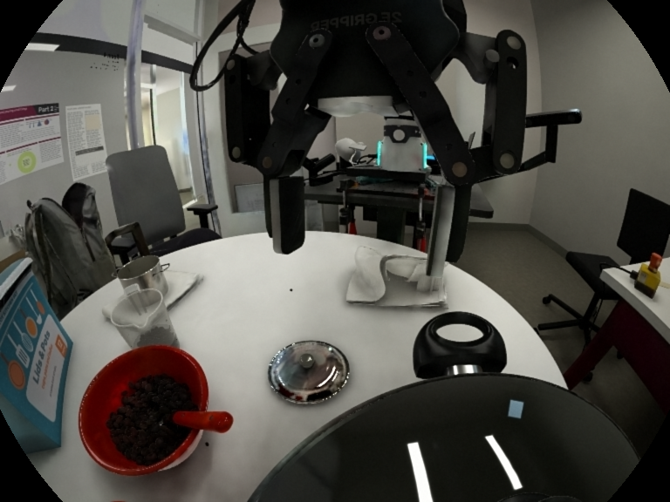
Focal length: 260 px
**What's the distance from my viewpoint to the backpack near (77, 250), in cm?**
53.3

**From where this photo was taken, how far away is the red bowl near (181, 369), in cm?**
23.0

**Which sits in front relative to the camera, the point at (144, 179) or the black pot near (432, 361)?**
black pot near (432, 361)

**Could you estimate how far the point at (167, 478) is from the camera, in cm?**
13.5

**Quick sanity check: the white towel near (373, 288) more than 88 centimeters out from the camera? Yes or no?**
No

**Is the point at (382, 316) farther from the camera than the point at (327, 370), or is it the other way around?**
point at (382, 316)

